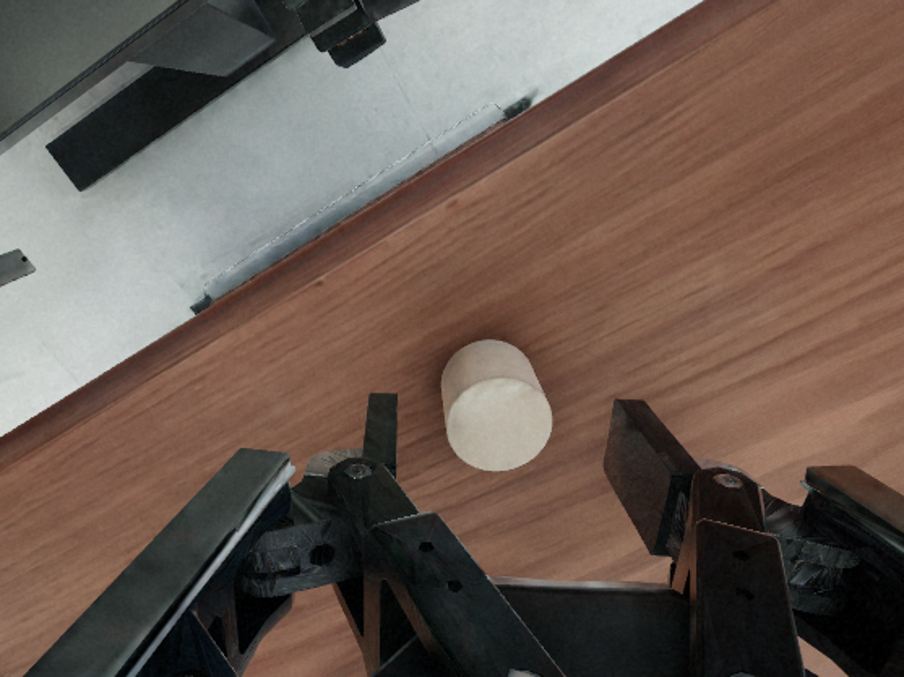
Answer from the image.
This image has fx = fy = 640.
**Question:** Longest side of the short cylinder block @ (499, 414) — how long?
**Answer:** It comes to about 40 mm.

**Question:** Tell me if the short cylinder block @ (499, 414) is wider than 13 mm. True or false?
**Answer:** True.

